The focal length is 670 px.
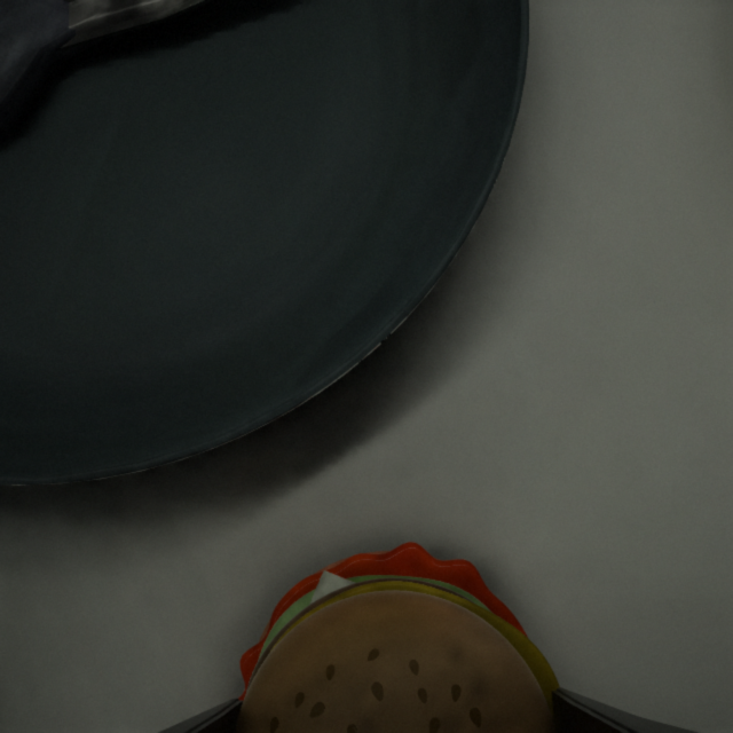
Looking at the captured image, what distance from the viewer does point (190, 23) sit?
21.2cm

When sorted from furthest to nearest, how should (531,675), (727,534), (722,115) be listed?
1. (722,115)
2. (727,534)
3. (531,675)

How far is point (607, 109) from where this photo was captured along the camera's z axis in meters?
0.212

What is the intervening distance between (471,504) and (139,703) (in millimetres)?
107

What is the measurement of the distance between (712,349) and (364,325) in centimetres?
10.4

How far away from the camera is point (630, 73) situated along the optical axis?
0.213 m

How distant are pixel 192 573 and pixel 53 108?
147 millimetres

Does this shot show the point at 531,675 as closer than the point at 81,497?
Yes

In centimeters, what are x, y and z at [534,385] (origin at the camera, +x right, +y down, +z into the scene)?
(4.9, 0.6, 19.8)

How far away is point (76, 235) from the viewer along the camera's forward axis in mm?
202

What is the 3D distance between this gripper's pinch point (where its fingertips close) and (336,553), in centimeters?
5.2

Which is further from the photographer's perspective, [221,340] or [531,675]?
[221,340]

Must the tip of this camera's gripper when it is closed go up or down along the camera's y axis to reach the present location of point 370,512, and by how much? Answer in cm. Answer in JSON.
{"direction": "up", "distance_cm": 3.3}

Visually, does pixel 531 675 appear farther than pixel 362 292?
No

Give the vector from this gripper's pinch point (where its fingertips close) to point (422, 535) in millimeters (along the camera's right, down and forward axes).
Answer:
(10, -26, 46)

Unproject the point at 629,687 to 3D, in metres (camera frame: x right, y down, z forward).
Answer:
(0.072, 0.088, 0.184)

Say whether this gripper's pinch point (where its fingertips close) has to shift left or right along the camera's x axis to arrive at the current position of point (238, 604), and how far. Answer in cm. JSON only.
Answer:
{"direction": "left", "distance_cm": 4.1}

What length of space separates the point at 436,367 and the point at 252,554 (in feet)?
0.248

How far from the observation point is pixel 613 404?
196 millimetres

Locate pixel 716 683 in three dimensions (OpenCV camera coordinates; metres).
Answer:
(0.095, 0.086, 0.183)

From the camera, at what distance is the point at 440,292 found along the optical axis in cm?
20.3

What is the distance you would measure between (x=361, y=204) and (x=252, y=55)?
0.059 metres

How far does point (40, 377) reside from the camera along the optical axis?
195mm

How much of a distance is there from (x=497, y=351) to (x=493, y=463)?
33 millimetres

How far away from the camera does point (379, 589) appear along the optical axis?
0.145m

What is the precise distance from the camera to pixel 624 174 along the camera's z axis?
20.8 centimetres

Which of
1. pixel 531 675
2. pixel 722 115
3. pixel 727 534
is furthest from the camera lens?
pixel 722 115
